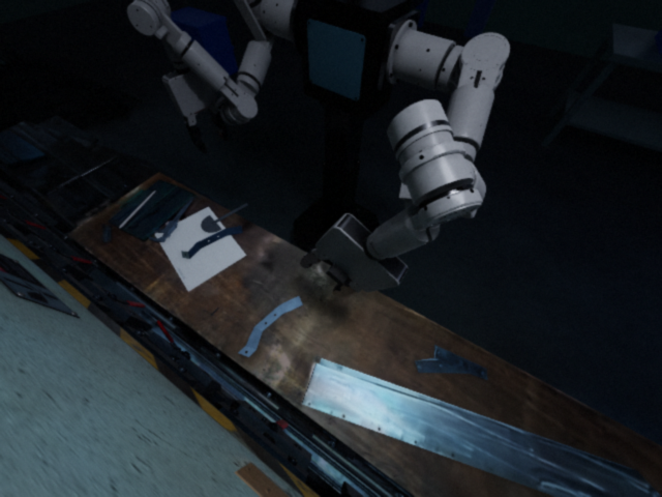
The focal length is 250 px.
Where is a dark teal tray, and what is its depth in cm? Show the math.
Pixel: (155, 220)
Endpoints: (125, 231), (178, 187)
Span in the image = sqrt((178 - 125)**2 + (231 - 187)**2) = 69 px
Real span ~ 26.4 cm
Distance from the camera = focal length * real span / span in the image = 250 * 26.4 / 69 = 95.7 cm
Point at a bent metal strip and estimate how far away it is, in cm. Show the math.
Pixel: (257, 331)
Endpoints: (239, 353), (298, 296)
Span in the image = sqrt((298 - 239)**2 + (353 - 296)**2) = 82 px
Real span ~ 23.5 cm
Distance from the camera = focal length * real span / span in the image = 250 * 23.5 / 82 = 71.6 cm
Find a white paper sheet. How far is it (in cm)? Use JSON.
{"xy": [186, 236], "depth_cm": 91.6}
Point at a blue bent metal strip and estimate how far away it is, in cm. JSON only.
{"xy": [199, 243], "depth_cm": 89.8}
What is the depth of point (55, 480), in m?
0.099
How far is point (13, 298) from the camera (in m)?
0.224
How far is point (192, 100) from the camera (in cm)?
90.9
